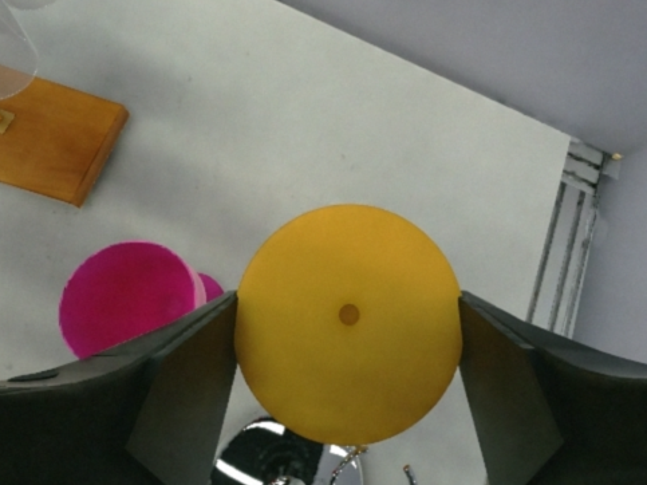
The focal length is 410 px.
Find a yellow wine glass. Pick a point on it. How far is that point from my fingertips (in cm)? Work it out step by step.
Where the fingertips would meet: pixel (348, 287), depth ≈ 14.1 cm
Yellow wine glass: pixel (359, 355), depth ≈ 13.2 cm
Ahead = object depth − fingertip depth = 13.2 − 14.1 = -0.9 cm
Right of the fingertips ≈ 0.4 cm
Down from the fingertips ≈ 2.0 cm
Distance = √(ahead² + right² + down²) = √((-0.9)² + 0.4² + 2.0²) = 2.2 cm
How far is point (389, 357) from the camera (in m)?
0.131
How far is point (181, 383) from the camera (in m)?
0.091
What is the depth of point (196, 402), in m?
0.100
